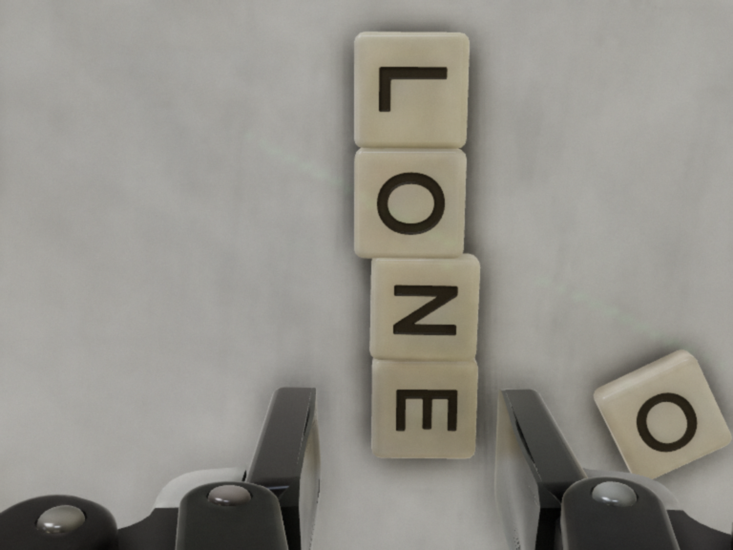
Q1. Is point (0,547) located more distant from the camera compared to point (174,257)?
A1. No

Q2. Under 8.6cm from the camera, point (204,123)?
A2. No

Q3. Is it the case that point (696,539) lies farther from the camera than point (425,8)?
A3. No

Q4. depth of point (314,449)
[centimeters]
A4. 12.5cm

